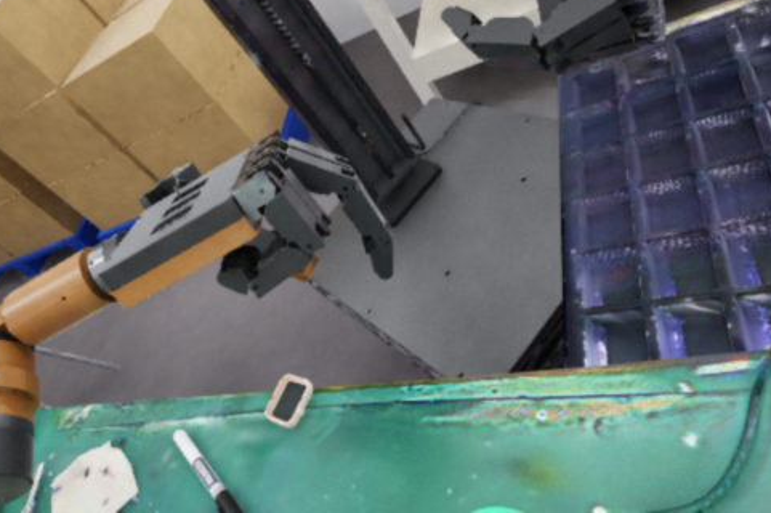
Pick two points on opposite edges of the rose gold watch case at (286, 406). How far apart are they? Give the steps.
Real span ≈ 4.5 cm
Endpoints: (278, 424), (301, 378)
Apparent span = √((301 − 278)² + (424 − 378)²) = 51 px
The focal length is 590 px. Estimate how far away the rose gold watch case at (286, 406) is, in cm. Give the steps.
Distance from the camera = focal length × real span / apparent span = 590 × 4.5 / 51 = 52.1 cm
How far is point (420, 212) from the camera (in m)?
1.192
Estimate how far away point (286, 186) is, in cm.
41.0
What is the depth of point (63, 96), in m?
2.207
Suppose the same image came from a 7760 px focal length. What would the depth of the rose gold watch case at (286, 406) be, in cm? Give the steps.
Distance from the camera = focal length × real span / apparent span = 7760 × 4.5 / 51 = 684.7 cm
